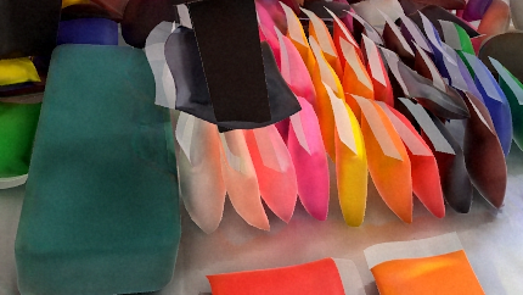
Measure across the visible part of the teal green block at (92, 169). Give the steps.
Actual size ~ 6.6 cm
Endpoints: (29, 169), (177, 169)
Size in pixels = 177 - 29 = 148 px
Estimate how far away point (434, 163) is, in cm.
31.3
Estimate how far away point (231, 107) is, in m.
0.229
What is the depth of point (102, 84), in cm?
31.7
